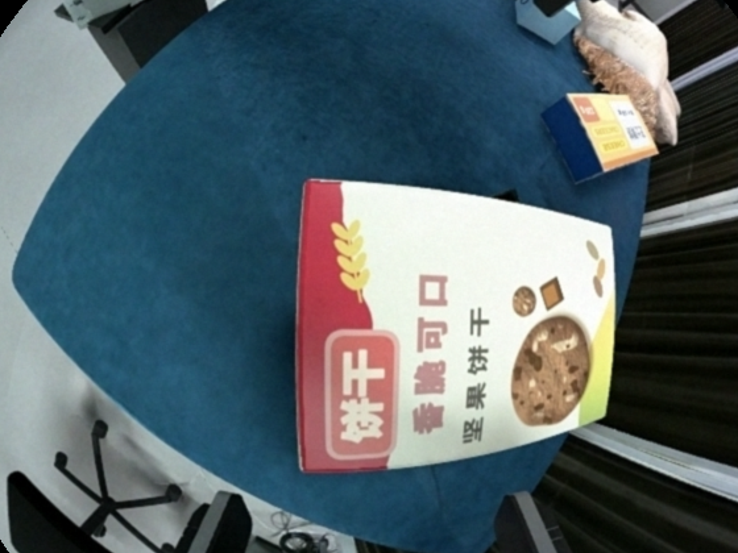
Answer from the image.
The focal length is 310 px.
the spot at x=486, y=390 from gripper fingertips - 5.8 centimetres
alignment offset from the tool axis to the cookie box seen at x=465, y=364 - right by 3.2 centimetres, up by 4.0 centimetres
side offset from the fingertips to the spot at x=327, y=235 - left by 1.4 centimetres
the cookie box seen at x=465, y=364 distance along gripper axis - 2.9 centimetres
forward distance from fingertips along the gripper's axis to the spot at x=327, y=235 - 3.2 centimetres
the spot at x=340, y=191 depth from viewpoint - 9.7 centimetres
the spot at x=340, y=191 L-R distance from jaws - left by 1.0 centimetres
